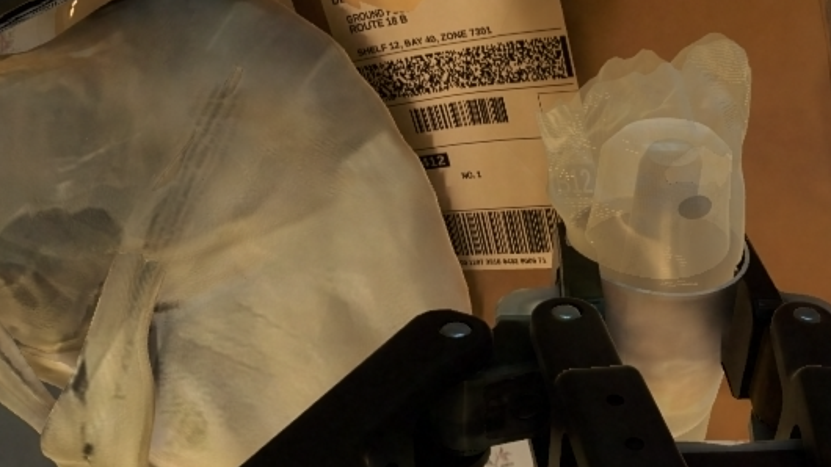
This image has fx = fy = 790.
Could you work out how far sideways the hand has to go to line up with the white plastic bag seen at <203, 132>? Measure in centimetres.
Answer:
Left by 13.2 centimetres.
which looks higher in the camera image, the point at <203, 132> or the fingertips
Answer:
The point at <203, 132>.
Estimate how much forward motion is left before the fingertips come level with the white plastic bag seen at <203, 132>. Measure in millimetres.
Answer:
80 millimetres.
